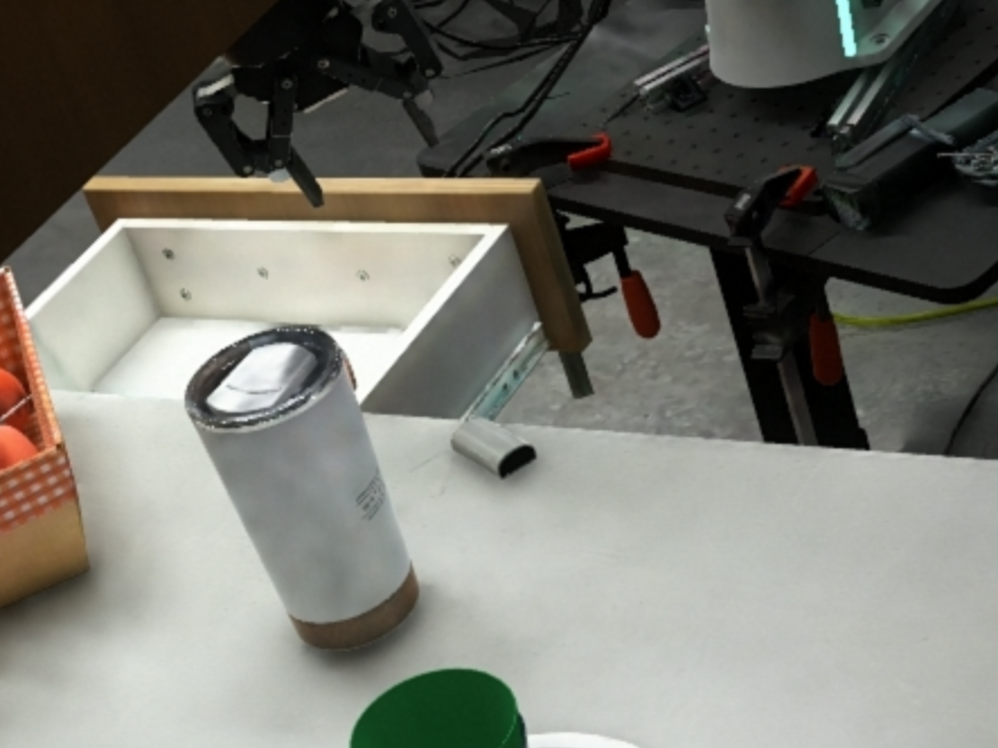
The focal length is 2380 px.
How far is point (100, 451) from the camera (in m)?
1.587
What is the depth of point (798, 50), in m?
1.871
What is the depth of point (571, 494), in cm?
137.8
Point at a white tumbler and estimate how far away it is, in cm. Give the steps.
Position in the image: (334, 483)
Edge pixels: (248, 535), (387, 487)
Apparent span = √((387 − 248)² + (535 − 487)²) = 147 px
Actual span ≈ 8.0 cm
Depth = focal length × actual span / apparent span = 2380 × 8.0 / 147 = 129.5 cm
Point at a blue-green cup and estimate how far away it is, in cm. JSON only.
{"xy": [467, 737], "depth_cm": 113.8}
